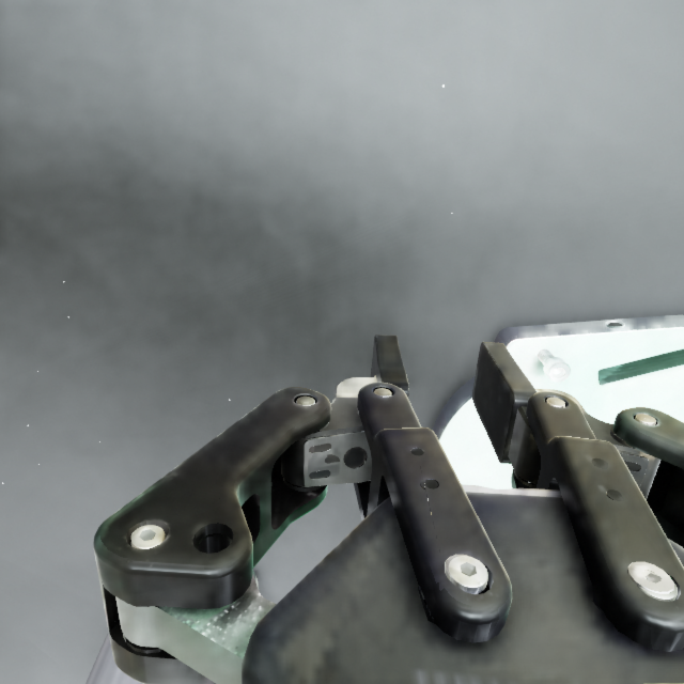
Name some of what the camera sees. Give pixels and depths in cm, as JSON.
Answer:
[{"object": "bolt", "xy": [558, 368], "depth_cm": 28.6}]

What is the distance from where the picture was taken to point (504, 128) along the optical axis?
277mm

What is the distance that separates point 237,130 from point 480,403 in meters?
0.204

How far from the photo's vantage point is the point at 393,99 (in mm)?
272

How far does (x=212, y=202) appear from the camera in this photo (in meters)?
0.294

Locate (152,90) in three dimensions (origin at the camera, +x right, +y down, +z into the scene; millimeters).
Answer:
(-100, -133, 272)

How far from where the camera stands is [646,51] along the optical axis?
26.3cm

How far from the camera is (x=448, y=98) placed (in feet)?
0.892

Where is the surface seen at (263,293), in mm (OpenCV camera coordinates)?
(-48, -30, 314)

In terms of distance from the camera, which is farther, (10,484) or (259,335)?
(10,484)

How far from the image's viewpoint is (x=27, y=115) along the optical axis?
27.7cm

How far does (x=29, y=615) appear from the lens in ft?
1.379

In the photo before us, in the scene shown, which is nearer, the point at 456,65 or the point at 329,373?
the point at 456,65

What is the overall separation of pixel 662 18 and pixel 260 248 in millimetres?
239

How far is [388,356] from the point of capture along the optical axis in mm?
149

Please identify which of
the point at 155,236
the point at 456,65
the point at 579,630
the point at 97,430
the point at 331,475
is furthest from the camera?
the point at 97,430

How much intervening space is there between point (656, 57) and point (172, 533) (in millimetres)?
316

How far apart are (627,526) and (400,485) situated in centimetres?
3.5
